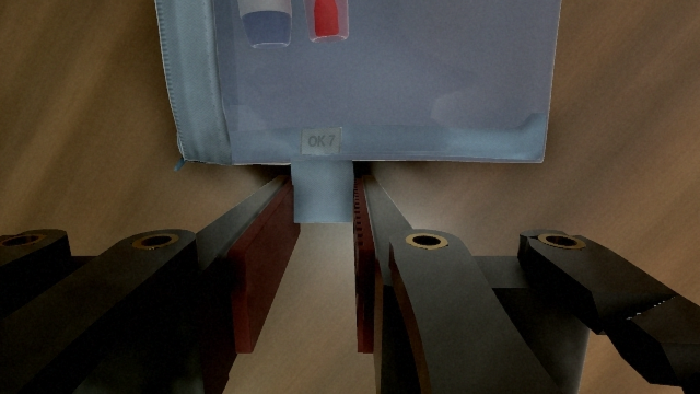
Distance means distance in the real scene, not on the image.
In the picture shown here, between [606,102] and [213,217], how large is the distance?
0.506 feet

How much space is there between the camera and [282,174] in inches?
5.28

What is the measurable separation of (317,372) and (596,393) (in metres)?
0.127

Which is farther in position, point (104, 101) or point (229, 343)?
point (104, 101)

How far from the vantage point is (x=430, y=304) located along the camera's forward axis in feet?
0.111

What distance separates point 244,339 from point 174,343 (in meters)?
0.019

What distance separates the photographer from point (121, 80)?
0.126m

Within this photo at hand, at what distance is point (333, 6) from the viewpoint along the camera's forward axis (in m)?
0.102

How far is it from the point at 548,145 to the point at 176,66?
129 millimetres

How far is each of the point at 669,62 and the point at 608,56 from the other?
0.88 inches

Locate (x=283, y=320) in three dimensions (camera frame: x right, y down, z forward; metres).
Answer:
(-0.028, 0.053, 0.149)

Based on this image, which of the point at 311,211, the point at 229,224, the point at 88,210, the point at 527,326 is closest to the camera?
the point at 527,326

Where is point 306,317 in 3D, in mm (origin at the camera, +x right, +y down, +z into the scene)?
(-18, 52, 149)

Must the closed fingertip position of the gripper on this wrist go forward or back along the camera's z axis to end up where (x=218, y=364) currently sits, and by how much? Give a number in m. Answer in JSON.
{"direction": "back", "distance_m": 0.071}

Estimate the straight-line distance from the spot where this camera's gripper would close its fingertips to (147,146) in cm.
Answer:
7.2

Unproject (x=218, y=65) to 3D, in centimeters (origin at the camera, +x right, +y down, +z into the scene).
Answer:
(-3.8, -3.8, 9.9)

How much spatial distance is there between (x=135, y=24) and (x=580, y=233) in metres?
0.184

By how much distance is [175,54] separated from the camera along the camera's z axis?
3.84 inches

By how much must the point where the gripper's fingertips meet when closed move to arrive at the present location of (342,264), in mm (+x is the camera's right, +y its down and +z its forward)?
(6, 24, 14)

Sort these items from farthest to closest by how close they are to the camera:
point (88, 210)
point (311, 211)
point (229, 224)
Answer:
1. point (88, 210)
2. point (311, 211)
3. point (229, 224)

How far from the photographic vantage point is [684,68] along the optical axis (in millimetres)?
125

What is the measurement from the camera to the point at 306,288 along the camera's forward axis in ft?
0.478

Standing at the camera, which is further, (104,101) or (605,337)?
(605,337)

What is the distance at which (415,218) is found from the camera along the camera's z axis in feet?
0.454

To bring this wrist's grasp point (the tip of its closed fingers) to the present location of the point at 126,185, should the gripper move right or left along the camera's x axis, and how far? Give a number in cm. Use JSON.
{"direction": "left", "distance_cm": 7.8}

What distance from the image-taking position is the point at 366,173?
134mm

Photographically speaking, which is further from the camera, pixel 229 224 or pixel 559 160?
pixel 559 160
